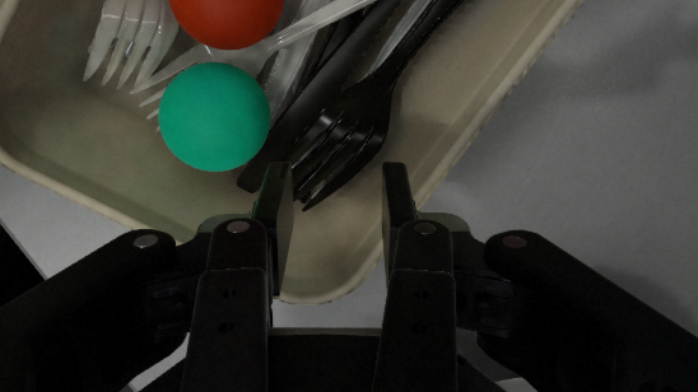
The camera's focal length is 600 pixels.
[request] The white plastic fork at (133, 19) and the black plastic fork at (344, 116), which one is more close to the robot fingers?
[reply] black plastic fork
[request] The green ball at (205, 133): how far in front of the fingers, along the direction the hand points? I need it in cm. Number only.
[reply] 2.9
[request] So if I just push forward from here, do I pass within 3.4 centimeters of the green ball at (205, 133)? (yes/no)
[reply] no
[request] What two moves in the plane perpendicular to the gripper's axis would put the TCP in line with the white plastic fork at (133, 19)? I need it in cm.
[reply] 7.1 left / 4.3 up
